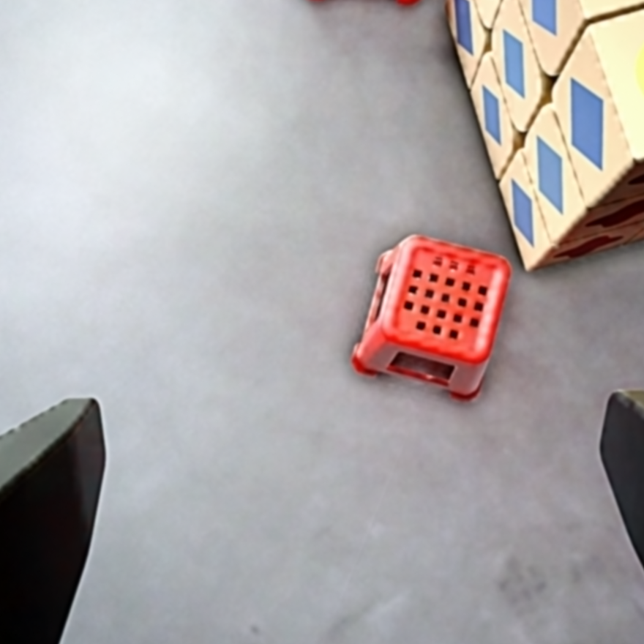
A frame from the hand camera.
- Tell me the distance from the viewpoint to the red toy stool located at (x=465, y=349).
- 19.9cm.
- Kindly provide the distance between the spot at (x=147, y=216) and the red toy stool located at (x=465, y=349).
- 11.0cm.
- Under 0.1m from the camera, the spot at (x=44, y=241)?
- No.
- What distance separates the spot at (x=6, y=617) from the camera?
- 7.6cm.
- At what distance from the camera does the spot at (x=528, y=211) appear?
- 22.5cm.
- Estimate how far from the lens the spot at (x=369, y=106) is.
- 25.3cm.
